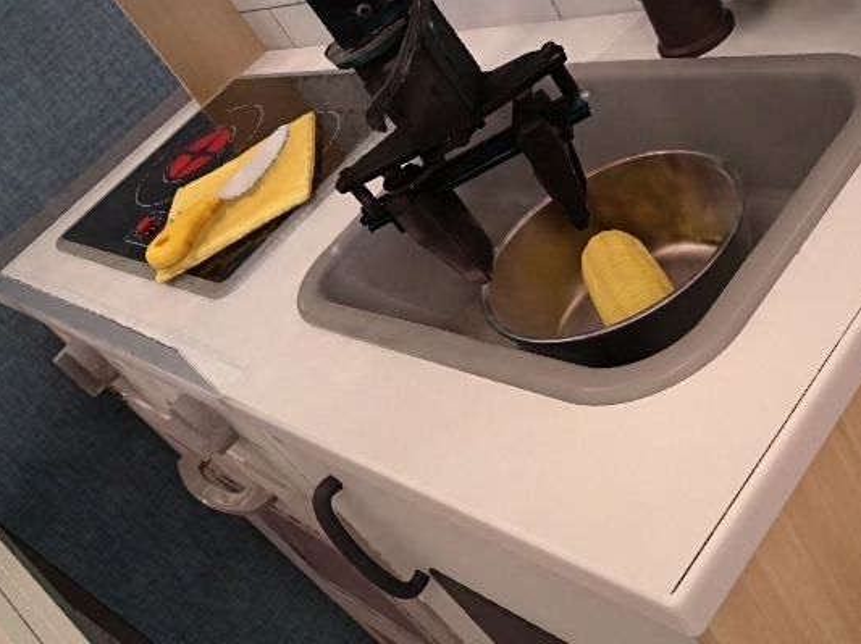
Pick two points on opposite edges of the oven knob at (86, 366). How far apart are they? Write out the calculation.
True size ≈ 3.9 cm
Endpoints: (65, 345), (106, 386)
Size in pixels = √((106 - 65)² + (386 - 345)²) = 58 px
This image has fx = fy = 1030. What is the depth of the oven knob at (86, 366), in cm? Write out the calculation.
Depth = focal length · true size / size in pixels = 1030 · 3.9 / 58 = 69.3 cm
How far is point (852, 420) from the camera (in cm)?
32.5
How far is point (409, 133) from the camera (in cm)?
38.4
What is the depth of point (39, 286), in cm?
69.9
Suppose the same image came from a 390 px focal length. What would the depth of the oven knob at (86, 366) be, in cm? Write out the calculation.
Depth = focal length · true size / size in pixels = 390 · 3.9 / 58 = 26.2 cm
